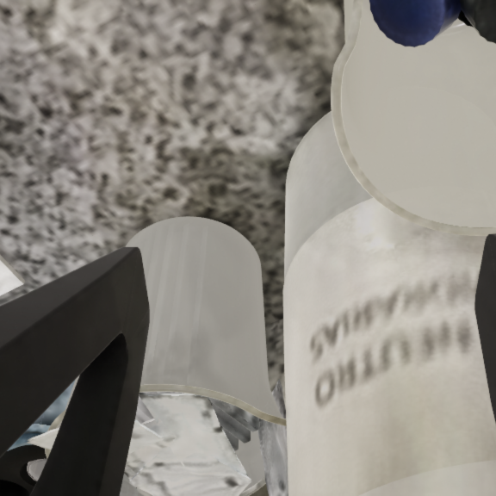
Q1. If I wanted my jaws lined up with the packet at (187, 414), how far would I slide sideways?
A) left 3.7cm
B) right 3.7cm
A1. A)

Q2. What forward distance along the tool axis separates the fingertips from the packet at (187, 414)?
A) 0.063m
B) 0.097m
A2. A)

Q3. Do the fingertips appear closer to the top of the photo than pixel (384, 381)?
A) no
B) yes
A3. B)

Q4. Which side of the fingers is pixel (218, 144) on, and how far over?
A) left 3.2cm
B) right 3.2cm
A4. A)

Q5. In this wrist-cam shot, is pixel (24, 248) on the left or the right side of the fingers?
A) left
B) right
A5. A)

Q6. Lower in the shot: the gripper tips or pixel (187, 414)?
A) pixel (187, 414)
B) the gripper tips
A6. A)

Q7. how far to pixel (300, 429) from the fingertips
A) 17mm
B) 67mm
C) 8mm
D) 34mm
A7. B)

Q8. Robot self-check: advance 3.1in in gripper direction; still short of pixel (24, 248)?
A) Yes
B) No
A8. A)

